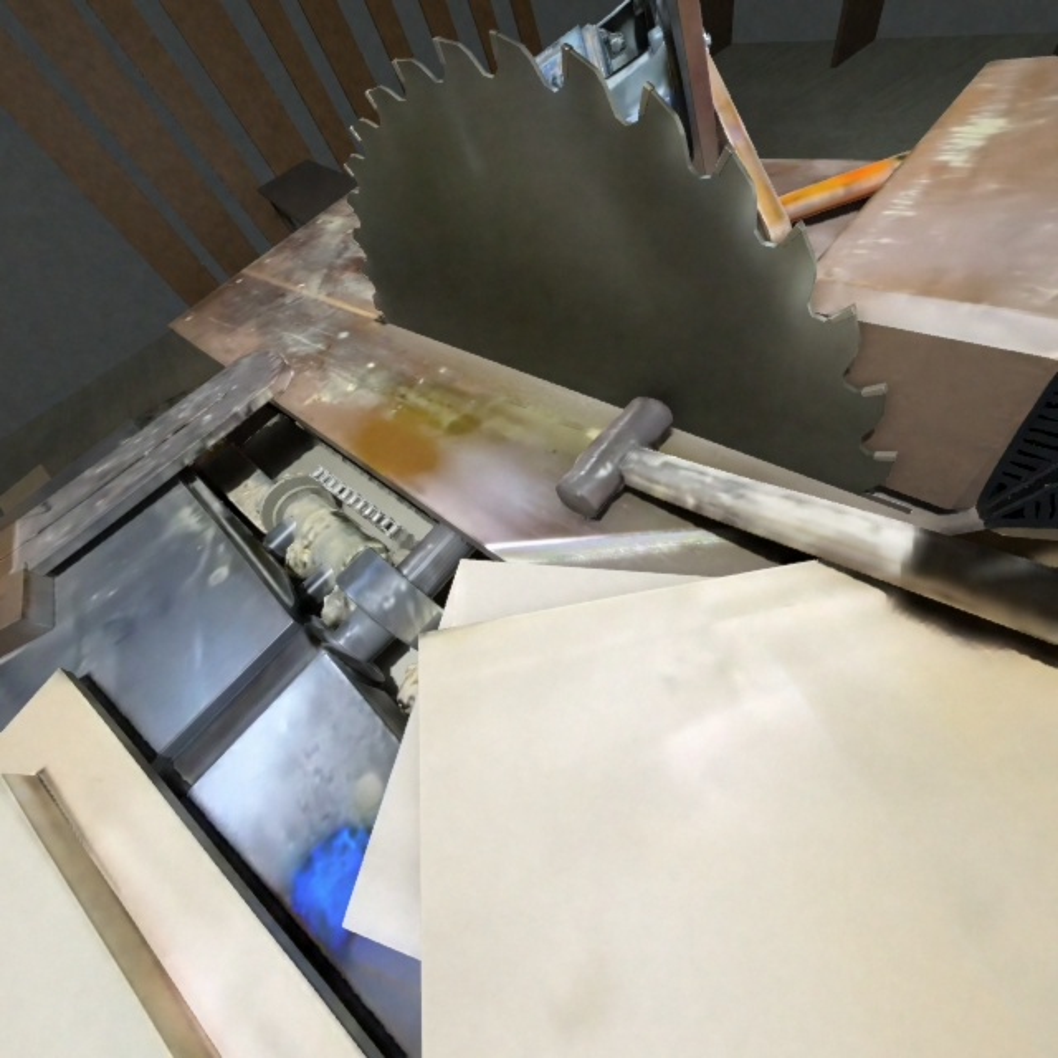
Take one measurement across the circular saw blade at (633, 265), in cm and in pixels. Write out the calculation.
True size: about 18.0 cm
Edge pixels: (586, 394), (683, 129)
Size in the image = sqrt((683 - 586)^2 + (394 - 129)^2) = 282 px
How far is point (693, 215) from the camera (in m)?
0.207
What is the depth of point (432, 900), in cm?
18.1
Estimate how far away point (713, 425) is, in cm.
29.8
